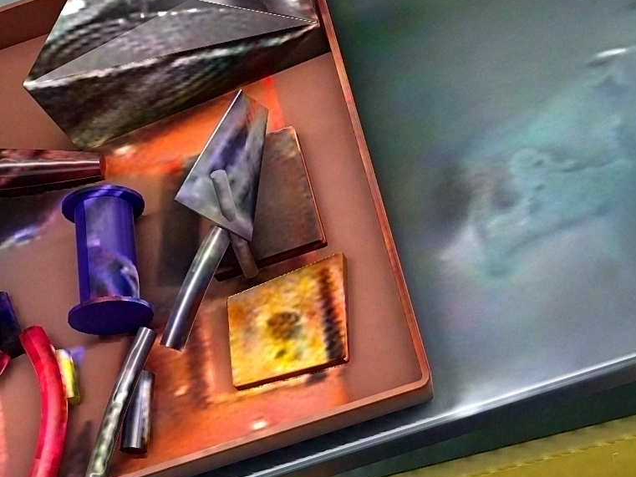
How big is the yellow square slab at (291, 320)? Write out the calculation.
True span: about 7.9 cm
Endpoints: (229, 337), (348, 306)
Span in pixels = sqrt((348 - 229)^2 + (337 - 306)^2) = 123 px
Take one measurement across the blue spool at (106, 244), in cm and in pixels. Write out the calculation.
True span: about 9.8 cm
Endpoints: (103, 184), (111, 334)
Span in pixels = sqrt((111 - 103)^2 + (334 - 184)^2) = 150 px
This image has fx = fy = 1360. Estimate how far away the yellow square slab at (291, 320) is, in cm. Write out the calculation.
Distance = focal length * true span / span in pixels = 1360 * 7.9 / 123 = 87.3 cm
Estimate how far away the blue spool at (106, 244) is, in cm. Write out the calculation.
Distance = focal length * true span / span in pixels = 1360 * 9.8 / 150 = 88.9 cm
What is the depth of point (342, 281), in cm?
86.7
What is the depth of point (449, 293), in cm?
86.5
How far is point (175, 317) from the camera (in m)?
0.84
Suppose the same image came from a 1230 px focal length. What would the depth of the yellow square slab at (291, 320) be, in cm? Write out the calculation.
Distance = focal length * true span / span in pixels = 1230 * 7.9 / 123 = 79.0 cm
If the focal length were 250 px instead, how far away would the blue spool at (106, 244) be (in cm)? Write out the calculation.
Distance = focal length * true span / span in pixels = 250 * 9.8 / 150 = 16.3 cm
